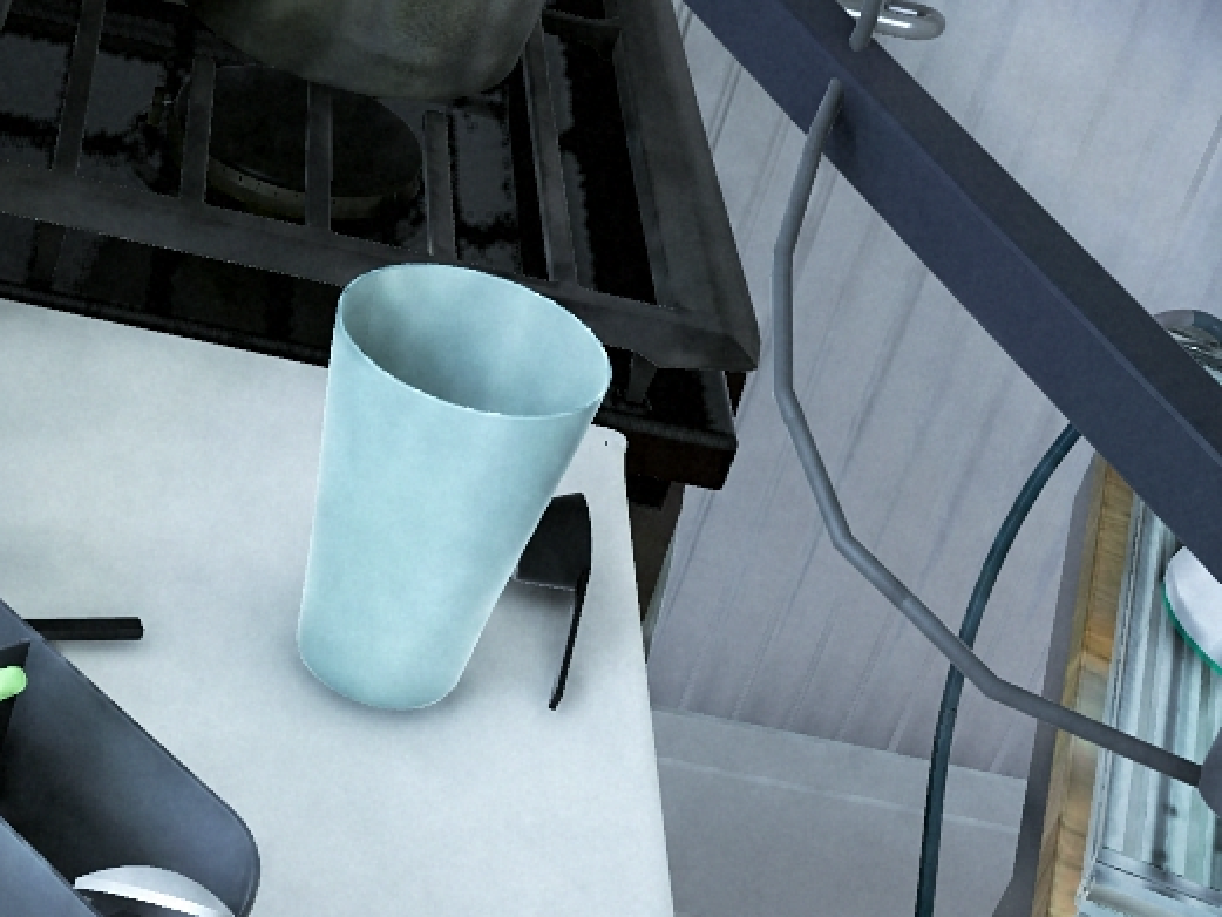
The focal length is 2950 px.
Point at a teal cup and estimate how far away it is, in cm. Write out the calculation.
Location: (409, 481)
Endpoints: (310, 670), (506, 279)
Apparent span = √((506 - 310)² + (670 - 279)²) = 437 px
Real span ≈ 14.4 cm
Distance from the camera = focal length × real span / apparent span = 2950 × 14.4 / 437 = 97.2 cm
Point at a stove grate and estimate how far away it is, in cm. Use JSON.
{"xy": [700, 252], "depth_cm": 123.1}
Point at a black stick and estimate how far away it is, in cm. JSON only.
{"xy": [57, 627], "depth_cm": 95.3}
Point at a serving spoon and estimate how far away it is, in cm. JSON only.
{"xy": [165, 894], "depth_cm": 58.3}
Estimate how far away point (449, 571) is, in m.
0.931
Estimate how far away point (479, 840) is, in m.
0.927
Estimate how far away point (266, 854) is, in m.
0.895
